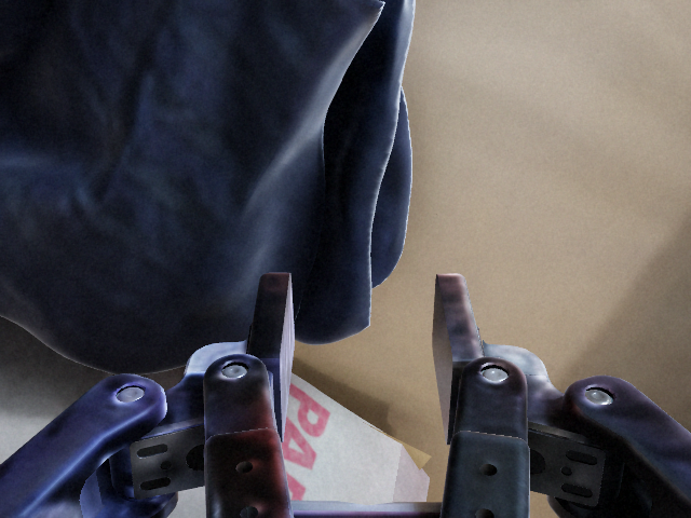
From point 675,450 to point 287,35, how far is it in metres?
0.117

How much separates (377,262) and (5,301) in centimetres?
11.3

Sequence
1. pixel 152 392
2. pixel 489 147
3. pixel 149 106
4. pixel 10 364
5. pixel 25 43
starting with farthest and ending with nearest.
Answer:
pixel 489 147, pixel 10 364, pixel 25 43, pixel 149 106, pixel 152 392

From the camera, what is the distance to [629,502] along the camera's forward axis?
0.138 metres

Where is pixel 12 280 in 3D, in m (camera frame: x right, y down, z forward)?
(-0.085, 0.005, 0.194)

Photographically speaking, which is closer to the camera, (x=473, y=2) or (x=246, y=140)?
(x=246, y=140)

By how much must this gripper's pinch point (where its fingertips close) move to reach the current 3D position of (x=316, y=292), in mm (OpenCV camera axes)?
(-13, 0, 56)

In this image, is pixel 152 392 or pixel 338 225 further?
pixel 338 225

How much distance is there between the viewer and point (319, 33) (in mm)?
171

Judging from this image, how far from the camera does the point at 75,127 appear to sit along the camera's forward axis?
0.660ft

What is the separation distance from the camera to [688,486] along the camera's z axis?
0.115m

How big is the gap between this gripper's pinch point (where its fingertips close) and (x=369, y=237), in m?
0.047

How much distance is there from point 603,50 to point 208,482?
0.228 meters

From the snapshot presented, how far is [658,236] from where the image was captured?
31.7 cm

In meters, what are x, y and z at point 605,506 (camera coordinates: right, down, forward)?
(0.048, 0.045, 0.140)

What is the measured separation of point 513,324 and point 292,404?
10.2 cm

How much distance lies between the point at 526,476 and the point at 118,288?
4.95 inches

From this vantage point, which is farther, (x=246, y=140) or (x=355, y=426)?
(x=355, y=426)

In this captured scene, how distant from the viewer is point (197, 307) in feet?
0.695

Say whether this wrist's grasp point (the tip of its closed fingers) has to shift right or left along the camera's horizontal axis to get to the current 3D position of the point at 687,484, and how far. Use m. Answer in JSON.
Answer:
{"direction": "right", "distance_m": 0.048}

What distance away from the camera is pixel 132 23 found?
179 millimetres

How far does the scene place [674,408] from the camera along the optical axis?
36.6 centimetres

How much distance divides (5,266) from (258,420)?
0.330 ft

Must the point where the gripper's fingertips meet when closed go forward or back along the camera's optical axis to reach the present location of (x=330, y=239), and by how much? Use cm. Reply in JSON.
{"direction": "forward", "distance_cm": 4.7}

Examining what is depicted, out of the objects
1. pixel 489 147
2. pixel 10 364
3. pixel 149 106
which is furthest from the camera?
pixel 489 147

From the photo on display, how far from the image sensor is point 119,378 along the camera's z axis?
0.136 m

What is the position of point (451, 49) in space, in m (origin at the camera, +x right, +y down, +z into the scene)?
(0.038, -0.074, 0.269)
